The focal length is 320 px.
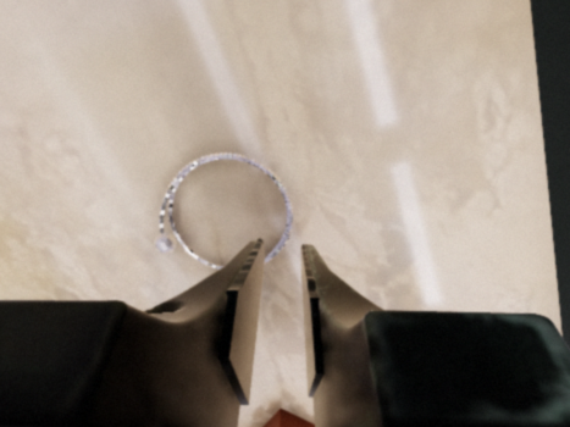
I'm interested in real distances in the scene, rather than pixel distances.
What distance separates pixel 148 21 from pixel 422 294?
7.77 inches

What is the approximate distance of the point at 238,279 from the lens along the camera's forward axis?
0.10 meters

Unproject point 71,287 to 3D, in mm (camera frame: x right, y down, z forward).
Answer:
(-125, 44, 188)

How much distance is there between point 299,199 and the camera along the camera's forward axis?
6.60 inches

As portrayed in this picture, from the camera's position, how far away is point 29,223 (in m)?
0.17

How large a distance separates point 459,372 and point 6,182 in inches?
8.36

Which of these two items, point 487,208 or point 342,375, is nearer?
point 342,375

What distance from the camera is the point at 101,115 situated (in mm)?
155

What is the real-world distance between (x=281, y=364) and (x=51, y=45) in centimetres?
20.9

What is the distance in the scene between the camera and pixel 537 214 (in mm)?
168

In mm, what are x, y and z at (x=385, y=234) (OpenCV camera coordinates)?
(55, 12, 174)

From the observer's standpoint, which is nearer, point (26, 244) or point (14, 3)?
point (14, 3)

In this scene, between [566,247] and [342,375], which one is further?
[566,247]

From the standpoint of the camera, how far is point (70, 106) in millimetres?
154

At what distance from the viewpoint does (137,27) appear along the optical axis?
142mm

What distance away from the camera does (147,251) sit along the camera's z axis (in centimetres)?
18.0

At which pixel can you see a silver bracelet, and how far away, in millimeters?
(161, 245), 153 millimeters

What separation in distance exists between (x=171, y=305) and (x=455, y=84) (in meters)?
0.15
